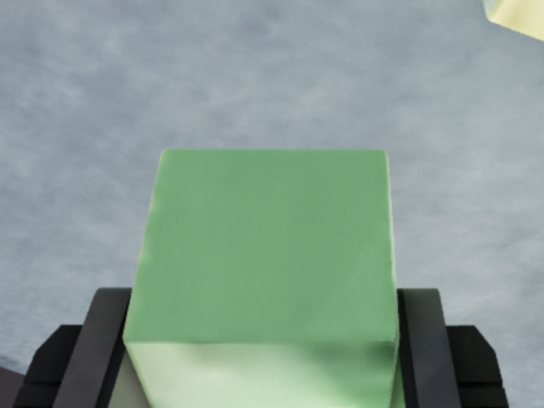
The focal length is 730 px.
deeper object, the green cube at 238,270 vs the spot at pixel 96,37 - The spot at pixel 96,37
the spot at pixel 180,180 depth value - 11 centimeters
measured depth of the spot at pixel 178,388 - 10 centimeters
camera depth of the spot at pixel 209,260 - 10 centimeters
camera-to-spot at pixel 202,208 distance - 11 centimeters
